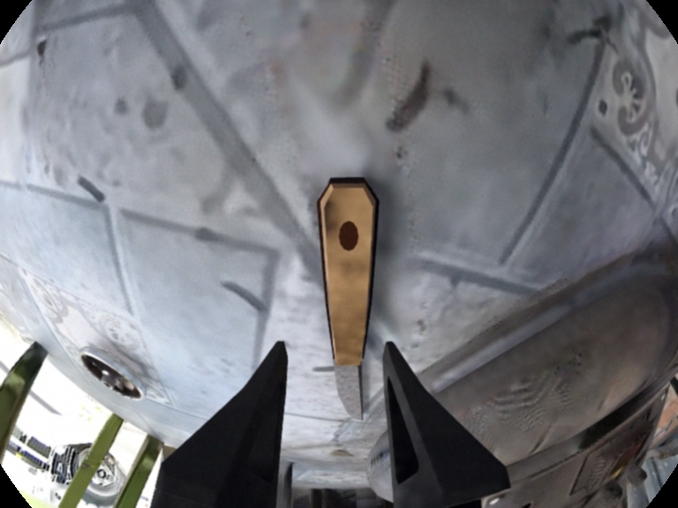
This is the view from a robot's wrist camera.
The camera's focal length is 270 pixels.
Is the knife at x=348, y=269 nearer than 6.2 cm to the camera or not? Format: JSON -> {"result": false}
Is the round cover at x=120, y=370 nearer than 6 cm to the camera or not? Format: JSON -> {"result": false}
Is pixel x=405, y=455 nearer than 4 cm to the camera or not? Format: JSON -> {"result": false}
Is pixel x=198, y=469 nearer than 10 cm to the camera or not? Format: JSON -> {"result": true}
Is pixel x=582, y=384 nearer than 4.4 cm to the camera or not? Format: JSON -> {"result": false}
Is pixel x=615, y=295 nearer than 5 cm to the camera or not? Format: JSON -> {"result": false}
